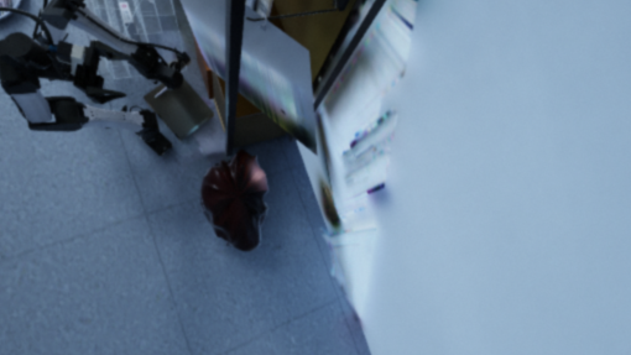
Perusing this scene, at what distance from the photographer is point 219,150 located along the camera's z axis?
4.843ft

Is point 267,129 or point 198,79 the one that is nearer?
point 267,129

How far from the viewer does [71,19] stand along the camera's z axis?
1.032m

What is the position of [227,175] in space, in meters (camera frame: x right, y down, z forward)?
(-0.315, -0.008, 1.222)

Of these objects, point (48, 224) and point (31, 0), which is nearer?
point (48, 224)

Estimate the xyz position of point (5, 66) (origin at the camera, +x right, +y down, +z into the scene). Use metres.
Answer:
(-0.708, -0.254, 0.806)

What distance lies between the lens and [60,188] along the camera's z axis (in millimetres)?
1298

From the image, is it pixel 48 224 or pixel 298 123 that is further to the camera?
pixel 48 224

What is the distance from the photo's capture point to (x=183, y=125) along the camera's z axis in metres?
1.421

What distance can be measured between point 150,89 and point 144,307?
868 mm

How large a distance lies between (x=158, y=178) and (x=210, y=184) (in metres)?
0.316

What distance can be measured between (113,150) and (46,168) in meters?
0.226

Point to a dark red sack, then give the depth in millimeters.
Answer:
(236, 222), 1192 millimeters

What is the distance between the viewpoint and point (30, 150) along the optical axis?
1.301m

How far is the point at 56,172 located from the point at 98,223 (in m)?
0.244

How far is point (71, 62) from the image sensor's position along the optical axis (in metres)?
0.769

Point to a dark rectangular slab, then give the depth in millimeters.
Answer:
(184, 111), 1434 millimeters

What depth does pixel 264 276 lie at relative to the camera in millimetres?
1413

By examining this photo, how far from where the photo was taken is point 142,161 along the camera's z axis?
1.390 metres
